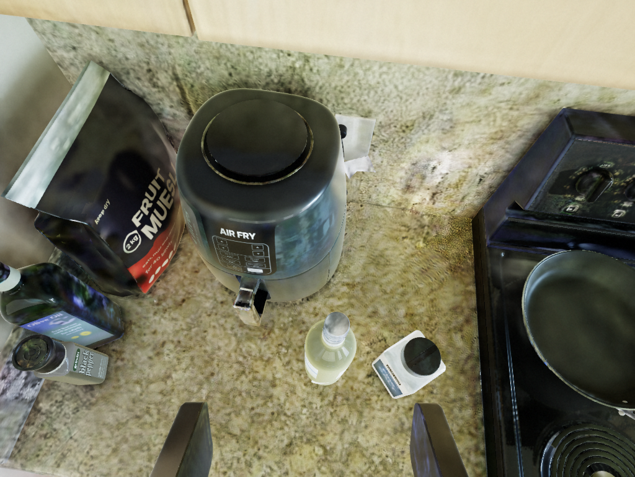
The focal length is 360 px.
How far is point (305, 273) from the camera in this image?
59.6 cm

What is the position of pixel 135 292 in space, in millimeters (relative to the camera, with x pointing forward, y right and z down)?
(728, -364, 109)

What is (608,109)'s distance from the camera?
1.773 feet

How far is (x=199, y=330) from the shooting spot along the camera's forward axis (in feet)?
2.330

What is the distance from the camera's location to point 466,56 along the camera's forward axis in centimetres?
19.1

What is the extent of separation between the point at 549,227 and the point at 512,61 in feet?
1.956

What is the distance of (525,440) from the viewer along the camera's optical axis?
0.595m

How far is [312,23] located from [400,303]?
635 millimetres

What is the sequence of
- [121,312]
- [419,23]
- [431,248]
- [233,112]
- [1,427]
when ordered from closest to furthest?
[419,23]
[233,112]
[1,427]
[121,312]
[431,248]

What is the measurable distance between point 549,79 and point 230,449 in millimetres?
673

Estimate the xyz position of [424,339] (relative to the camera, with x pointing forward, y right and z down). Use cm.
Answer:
(54.8, 16.1, 15.2)

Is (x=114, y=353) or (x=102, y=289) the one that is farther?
(x=102, y=289)

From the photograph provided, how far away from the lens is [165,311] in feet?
2.379

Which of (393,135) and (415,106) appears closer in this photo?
(415,106)

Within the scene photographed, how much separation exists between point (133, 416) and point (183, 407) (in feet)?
2.199

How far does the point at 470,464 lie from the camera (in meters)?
0.620

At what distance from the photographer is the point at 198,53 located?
55.6 centimetres
